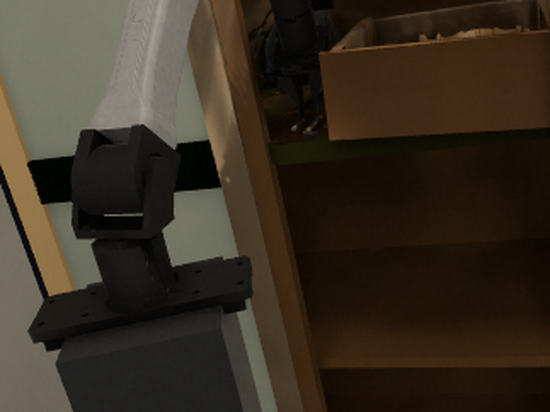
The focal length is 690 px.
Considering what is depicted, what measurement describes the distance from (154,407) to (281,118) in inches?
25.20

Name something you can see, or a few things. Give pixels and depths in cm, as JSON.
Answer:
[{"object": "wooden tool drawer", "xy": [407, 72], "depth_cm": 88.7}]

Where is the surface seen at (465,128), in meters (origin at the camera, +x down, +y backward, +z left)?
(-0.102, -0.896, -0.251)

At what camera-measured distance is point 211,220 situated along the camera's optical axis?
109.9cm

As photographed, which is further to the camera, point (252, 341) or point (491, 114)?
point (252, 341)

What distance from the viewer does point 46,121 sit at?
1.103 meters

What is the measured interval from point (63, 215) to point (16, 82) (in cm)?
23.2

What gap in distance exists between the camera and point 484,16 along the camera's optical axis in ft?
3.683

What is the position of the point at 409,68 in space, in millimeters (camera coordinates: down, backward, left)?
(-178, -885, -174)

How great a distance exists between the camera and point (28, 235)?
3.924 ft

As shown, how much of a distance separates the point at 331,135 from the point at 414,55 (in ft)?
0.519

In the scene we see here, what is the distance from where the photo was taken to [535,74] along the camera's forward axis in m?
0.845

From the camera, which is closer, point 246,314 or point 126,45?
point 126,45

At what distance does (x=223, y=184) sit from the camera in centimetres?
105.3

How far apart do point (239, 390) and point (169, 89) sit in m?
0.279

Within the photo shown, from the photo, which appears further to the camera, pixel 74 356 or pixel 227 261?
pixel 227 261

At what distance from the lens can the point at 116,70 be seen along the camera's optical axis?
2.044 ft

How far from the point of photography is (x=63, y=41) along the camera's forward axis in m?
1.037
